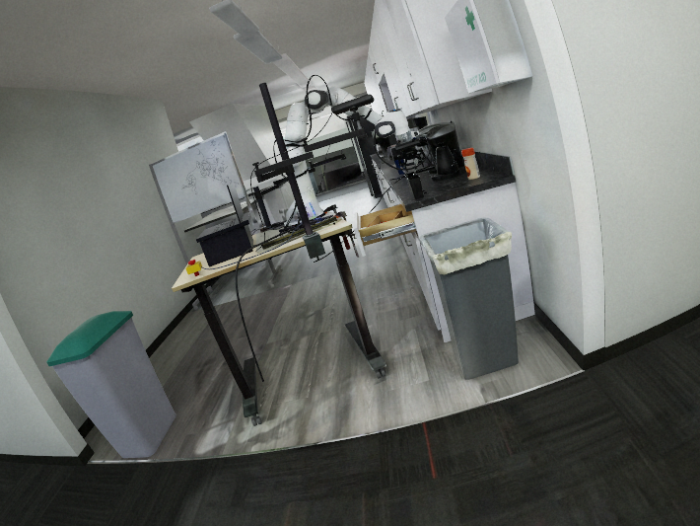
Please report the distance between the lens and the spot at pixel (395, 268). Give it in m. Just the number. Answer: 3.64
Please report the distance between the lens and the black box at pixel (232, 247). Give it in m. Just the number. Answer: 1.87
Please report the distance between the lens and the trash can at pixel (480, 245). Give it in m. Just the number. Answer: 1.57
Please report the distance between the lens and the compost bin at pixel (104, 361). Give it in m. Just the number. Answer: 1.75
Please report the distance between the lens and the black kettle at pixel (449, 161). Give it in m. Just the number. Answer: 2.31
